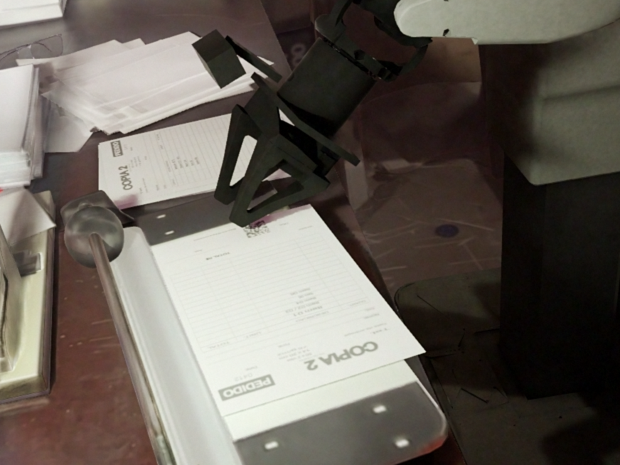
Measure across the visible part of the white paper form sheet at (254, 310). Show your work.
Actual size ≈ 13.7 cm
Opposite edges: (186, 333), (364, 275)
Size in the image = √((364 − 186)² + (333 − 275)²) = 187 px
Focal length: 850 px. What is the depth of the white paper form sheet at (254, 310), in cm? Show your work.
Distance from the camera = focal length × actual size ÷ size in the image = 850 × 13.7 ÷ 187 = 62.3 cm
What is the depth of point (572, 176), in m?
1.037
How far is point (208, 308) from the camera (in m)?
0.619
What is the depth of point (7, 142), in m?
0.875
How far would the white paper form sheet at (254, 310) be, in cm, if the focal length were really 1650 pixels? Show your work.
Distance from the camera = focal length × actual size ÷ size in the image = 1650 × 13.7 ÷ 187 = 120.9 cm
